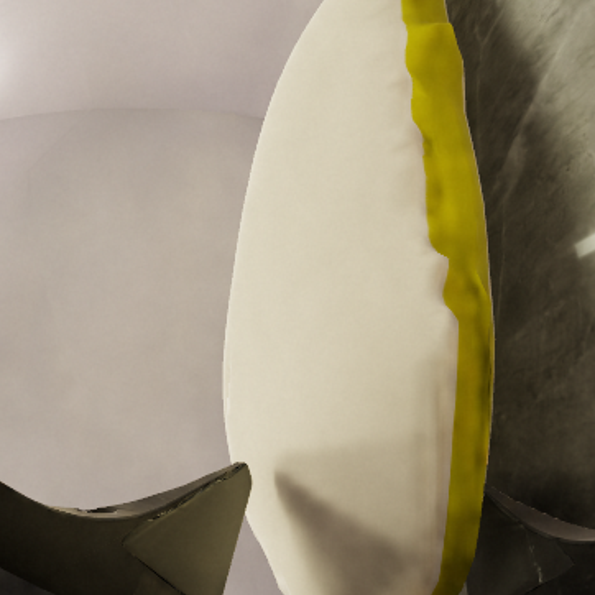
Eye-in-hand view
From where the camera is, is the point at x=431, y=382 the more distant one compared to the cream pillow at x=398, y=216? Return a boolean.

False

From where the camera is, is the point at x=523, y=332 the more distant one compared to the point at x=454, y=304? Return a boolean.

True

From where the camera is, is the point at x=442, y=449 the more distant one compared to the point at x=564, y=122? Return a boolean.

False

